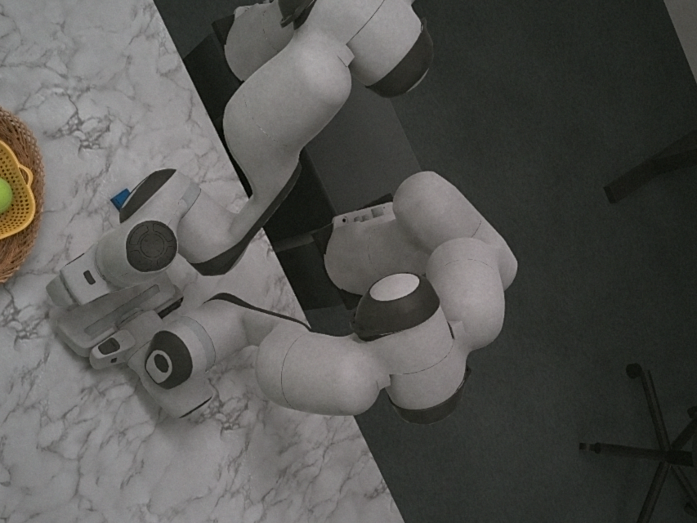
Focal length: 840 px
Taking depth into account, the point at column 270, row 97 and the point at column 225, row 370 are 2.2 ft apart.
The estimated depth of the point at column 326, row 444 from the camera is 5.4 ft.
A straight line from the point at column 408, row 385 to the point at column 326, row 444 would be 1.9 ft long.
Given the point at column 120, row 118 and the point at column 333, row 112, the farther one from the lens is the point at column 120, row 118.
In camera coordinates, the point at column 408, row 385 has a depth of 3.7 ft.
